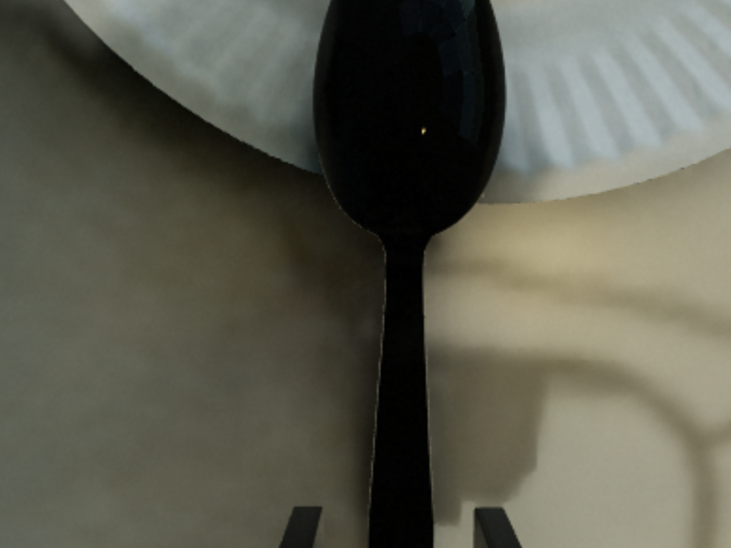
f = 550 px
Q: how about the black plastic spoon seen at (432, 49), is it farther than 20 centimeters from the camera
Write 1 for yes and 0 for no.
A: 0
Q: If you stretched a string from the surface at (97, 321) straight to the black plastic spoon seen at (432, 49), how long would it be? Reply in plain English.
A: The surface at (97, 321) and the black plastic spoon seen at (432, 49) are 10.7 centimeters apart.
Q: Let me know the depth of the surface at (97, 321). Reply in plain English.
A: The surface at (97, 321) lies at roughly 14.4 centimeters from the camera.
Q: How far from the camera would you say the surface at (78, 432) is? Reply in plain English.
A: The camera sees the surface at (78, 432) at a depth of 14.9 centimeters.
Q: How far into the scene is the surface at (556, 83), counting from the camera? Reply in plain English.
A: The surface at (556, 83) appears at a camera distance of 12.0 centimeters.
